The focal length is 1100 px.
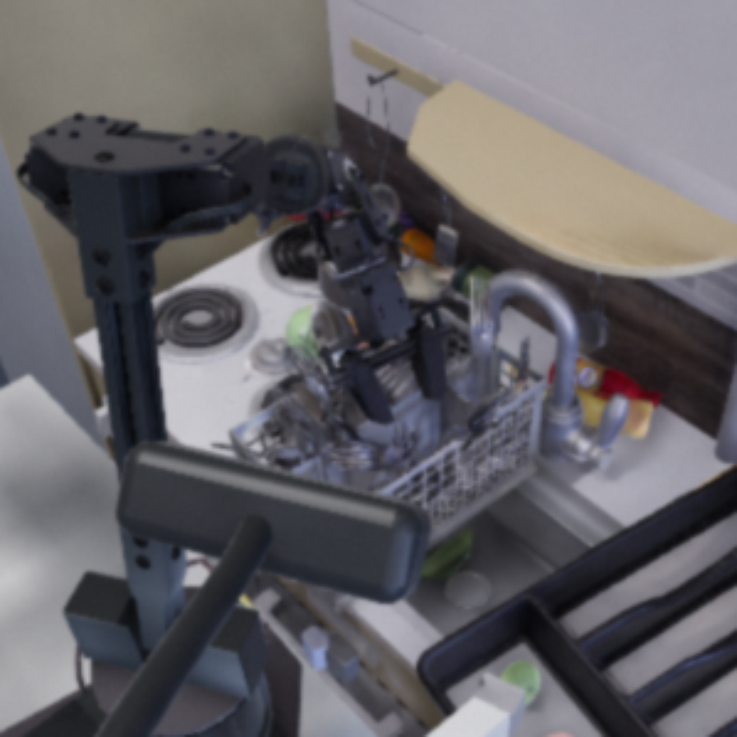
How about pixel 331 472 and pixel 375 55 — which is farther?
pixel 375 55

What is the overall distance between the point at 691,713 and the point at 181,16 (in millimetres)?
781

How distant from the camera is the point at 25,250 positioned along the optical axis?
1.157 meters

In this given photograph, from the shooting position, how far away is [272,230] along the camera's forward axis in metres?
1.302

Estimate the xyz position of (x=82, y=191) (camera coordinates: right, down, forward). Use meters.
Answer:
(-0.122, -0.076, 0.481)

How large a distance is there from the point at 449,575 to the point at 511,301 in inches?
12.92

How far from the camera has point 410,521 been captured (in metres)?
0.329

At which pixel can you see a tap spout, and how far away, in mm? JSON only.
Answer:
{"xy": [538, 284], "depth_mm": 922}

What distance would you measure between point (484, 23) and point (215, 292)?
1.338 feet

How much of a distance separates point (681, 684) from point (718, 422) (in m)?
0.285

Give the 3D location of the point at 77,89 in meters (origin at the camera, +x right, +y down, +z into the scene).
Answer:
(-0.269, -0.257, 1.048)

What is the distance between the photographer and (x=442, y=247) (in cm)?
117.9

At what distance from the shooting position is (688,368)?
1012mm

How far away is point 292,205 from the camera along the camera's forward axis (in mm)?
696

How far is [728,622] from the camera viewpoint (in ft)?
2.878

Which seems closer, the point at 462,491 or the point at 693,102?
the point at 693,102

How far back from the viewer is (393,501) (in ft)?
1.102

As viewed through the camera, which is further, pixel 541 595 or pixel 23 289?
pixel 23 289
